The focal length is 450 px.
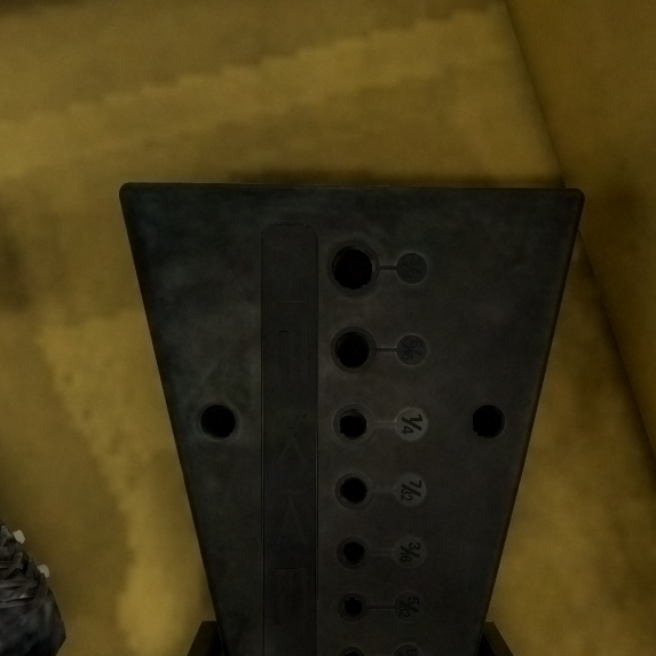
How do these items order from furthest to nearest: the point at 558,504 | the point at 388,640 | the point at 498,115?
1. the point at 498,115
2. the point at 558,504
3. the point at 388,640

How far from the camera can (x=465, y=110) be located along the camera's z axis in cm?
18.8

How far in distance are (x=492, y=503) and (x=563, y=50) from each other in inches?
6.25

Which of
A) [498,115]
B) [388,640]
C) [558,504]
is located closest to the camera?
[388,640]

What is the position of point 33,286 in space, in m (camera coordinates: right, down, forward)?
(-0.111, -0.015, 0.173)

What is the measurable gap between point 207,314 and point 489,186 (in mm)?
123

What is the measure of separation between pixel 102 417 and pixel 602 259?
19.3 cm

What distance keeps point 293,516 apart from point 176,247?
83 mm

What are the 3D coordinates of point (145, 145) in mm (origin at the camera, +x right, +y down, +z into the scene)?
(-72, -71, 185)

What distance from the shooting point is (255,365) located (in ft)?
0.41

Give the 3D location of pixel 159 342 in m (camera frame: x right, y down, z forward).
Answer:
(-0.047, 0.005, 0.126)

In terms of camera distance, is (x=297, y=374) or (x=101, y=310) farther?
(x=101, y=310)

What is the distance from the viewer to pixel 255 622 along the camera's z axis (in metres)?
0.12

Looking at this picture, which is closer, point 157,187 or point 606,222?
point 157,187

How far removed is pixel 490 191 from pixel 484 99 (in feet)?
0.28

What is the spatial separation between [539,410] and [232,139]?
15.8cm

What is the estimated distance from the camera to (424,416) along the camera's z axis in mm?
125

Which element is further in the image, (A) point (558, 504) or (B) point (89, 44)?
(B) point (89, 44)

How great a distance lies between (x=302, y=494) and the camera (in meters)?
0.12

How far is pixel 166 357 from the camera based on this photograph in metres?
0.13

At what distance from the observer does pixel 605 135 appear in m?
0.15

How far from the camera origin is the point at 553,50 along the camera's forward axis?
173mm

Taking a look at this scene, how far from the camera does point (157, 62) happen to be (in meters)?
0.19
